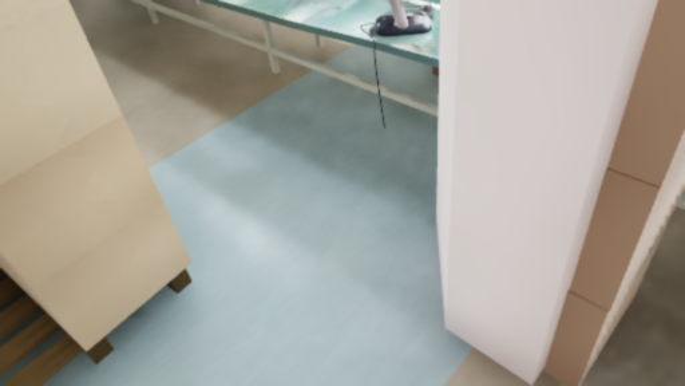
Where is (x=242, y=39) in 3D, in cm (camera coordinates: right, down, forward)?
(-69.8, -107.3, 357.0)

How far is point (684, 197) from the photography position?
6.571ft

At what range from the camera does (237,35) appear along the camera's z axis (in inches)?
141.82

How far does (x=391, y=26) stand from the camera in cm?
214.5

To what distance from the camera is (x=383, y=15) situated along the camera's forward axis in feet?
7.362

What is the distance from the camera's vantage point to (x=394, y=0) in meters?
2.054

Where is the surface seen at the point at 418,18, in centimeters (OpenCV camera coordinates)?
(32.2, -74.4, 217.1)

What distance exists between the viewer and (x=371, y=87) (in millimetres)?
2907

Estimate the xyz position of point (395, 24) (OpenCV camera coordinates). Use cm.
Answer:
(22.3, -70.7, 214.7)

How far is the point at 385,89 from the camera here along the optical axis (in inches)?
112.17

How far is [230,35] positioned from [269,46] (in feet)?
1.469

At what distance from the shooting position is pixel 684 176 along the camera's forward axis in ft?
4.615

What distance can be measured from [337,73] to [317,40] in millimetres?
782

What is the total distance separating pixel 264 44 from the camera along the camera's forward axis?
11.291 feet
